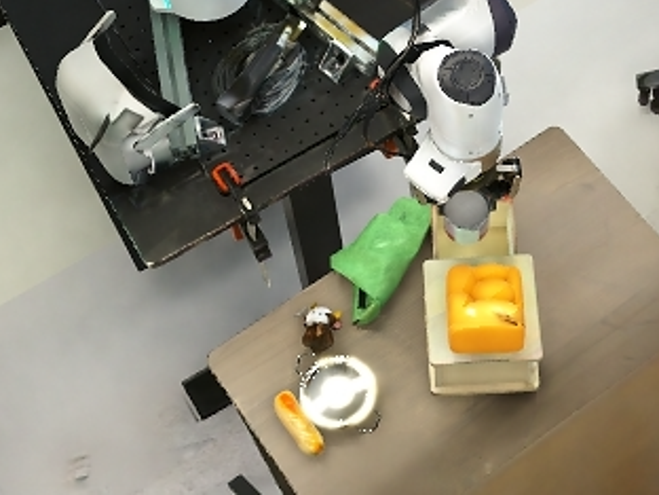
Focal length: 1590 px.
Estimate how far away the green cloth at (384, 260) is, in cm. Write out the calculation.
Physical span ≈ 8.7 cm
Endpoints: (354, 239), (403, 273)
Span in the image = √((403 - 354)² + (273 - 239)²) = 60 px
Depth = focal length × physical span / span in the image = 1590 × 8.7 / 60 = 230.5 cm
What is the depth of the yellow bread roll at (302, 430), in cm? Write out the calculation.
Physical span ≈ 9.8 cm
Endpoints: (279, 395), (319, 454)
Span in the image = √((319 - 279)² + (454 - 395)²) = 71 px
Depth = focal length × physical span / span in the image = 1590 × 9.8 / 71 = 219.5 cm
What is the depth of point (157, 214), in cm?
227.9
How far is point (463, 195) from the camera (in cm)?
215.5
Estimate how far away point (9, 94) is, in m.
3.35
